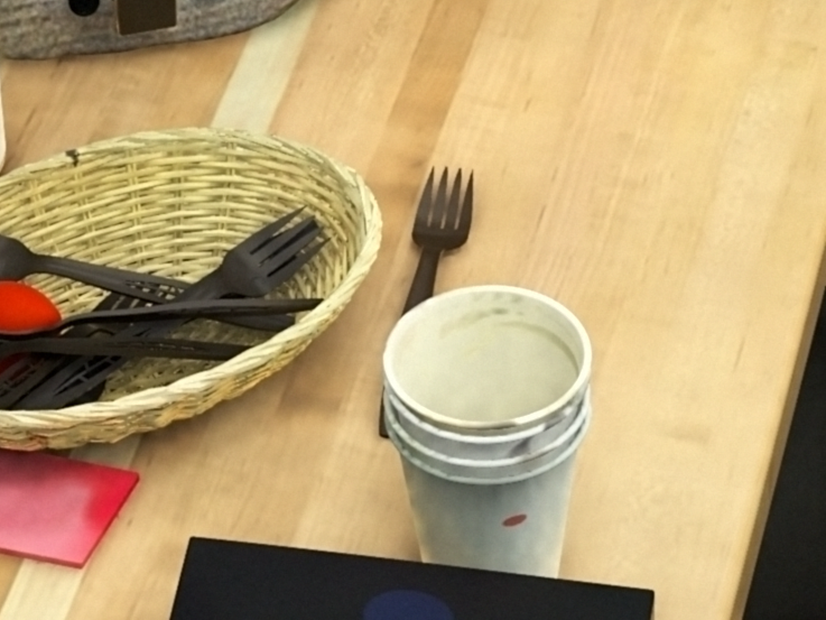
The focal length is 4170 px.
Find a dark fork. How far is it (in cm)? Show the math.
Pixel: (242, 268)
Endpoints: (235, 246), (267, 293)
Size in pixels = √((267 - 235)² + (293 - 246)²) = 57 px
Real size ≈ 2.5 cm
Depth = focal length × real size / size in pixels = 4170 × 2.5 / 57 = 182.9 cm
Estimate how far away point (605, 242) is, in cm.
184.8
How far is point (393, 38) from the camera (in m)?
1.97
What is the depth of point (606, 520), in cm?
171.4
